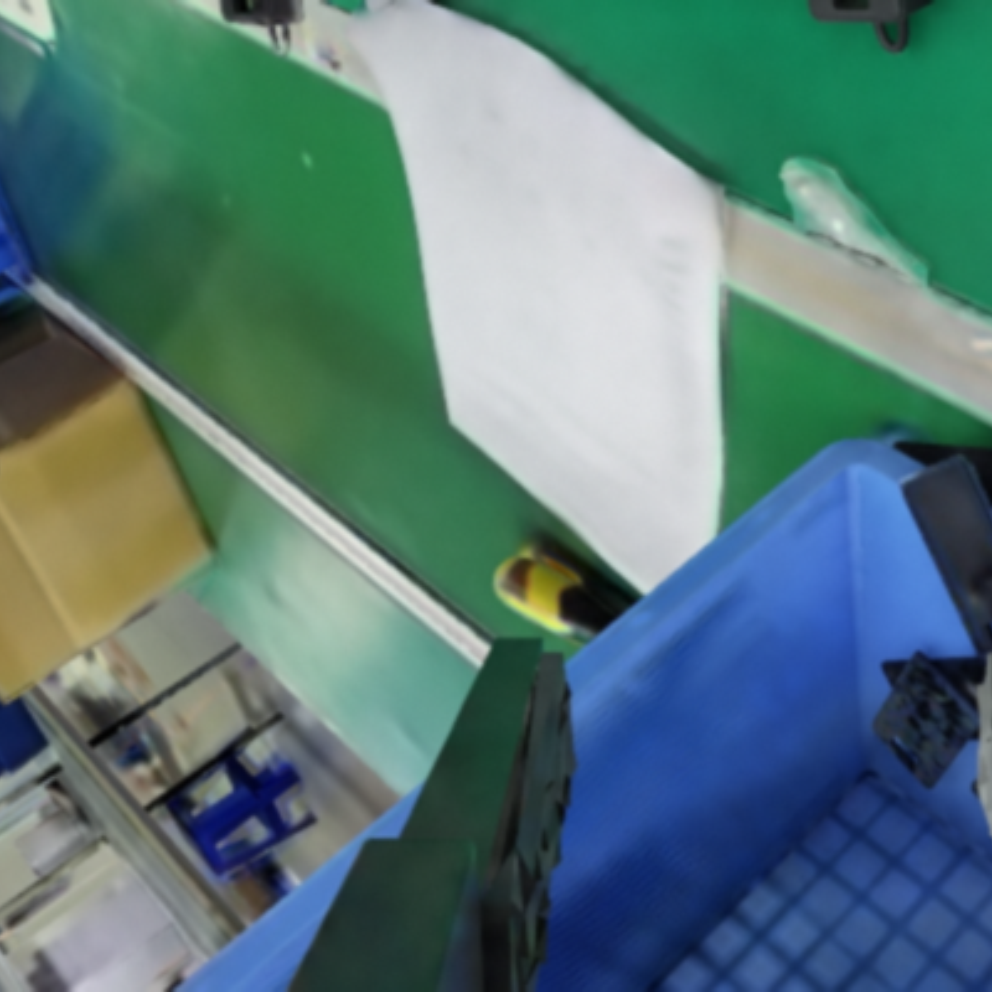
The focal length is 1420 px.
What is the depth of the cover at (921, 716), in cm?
53.4
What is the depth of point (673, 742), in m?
0.488
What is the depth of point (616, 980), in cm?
53.2
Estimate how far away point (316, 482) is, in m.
1.056
